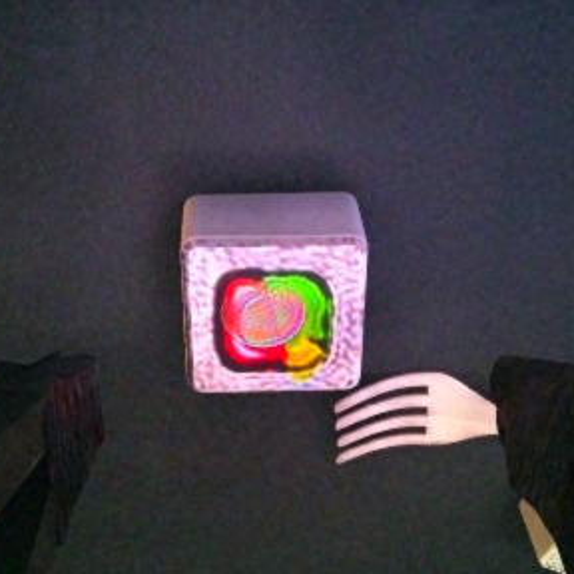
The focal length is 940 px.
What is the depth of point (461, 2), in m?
0.180
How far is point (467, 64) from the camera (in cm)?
18.7
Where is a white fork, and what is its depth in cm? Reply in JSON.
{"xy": [459, 417], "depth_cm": 23.1}
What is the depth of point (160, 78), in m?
0.189
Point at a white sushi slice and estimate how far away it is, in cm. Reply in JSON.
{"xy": [272, 329], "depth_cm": 19.5}
